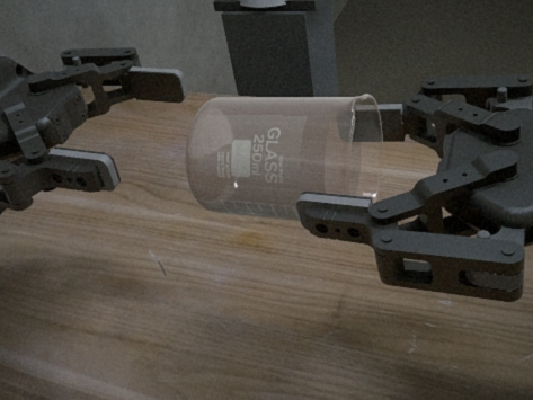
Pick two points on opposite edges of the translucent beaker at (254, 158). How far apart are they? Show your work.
Physical size ≈ 11.6 cm
Opposite edges: (184, 160), (382, 156)
Apparent size = sqrt((382 - 184)^2 + (160 - 156)^2) = 198 px
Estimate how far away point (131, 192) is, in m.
0.596
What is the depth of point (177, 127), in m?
0.676
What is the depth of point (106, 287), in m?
0.497
